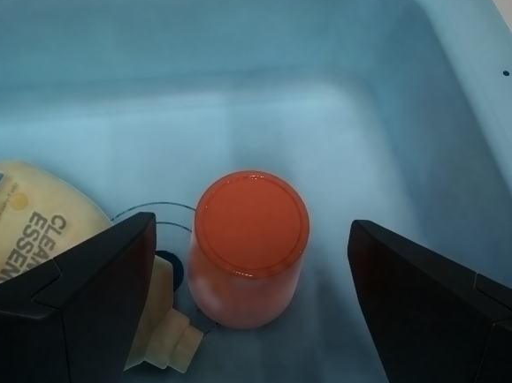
What width must the gripper clear to close on the red tumbler, in centimeters? Digits only.
=> 3.0
Can you tell how far the red tumbler is from the camera, in centimeters? Digits only.
=> 11.5
